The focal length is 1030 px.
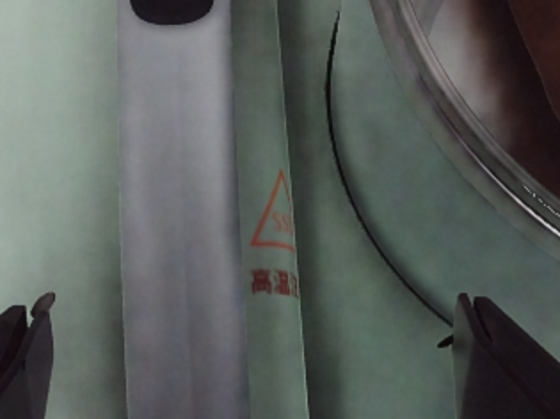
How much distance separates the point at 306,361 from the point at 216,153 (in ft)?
0.26

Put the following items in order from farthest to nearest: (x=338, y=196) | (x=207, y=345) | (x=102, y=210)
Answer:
(x=338, y=196), (x=102, y=210), (x=207, y=345)

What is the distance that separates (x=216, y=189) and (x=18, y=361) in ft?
0.25

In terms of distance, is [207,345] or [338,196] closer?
[207,345]

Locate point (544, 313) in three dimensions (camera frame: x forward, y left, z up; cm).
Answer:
(20.9, -5.3, -2.1)

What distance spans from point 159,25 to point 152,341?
0.06 meters

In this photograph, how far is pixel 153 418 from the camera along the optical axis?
17.5cm

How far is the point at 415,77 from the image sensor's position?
0.590 feet

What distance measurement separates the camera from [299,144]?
0.878 feet

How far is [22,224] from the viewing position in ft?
0.73

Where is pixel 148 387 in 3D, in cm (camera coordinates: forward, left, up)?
(17.7, 2.3, -3.1)

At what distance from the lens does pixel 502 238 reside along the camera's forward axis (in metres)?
0.19

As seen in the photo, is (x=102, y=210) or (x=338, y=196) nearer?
(x=102, y=210)

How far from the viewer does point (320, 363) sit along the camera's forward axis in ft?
0.82

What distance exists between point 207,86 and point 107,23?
54 mm

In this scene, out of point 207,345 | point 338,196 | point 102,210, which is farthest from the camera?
point 338,196

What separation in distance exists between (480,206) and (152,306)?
61 mm

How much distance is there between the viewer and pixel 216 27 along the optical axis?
0.651 feet

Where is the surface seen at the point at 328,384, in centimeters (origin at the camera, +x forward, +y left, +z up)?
(25.0, -1.2, -4.2)

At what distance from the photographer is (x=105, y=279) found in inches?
8.65

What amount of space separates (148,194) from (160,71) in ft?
0.08

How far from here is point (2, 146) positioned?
0.746 ft
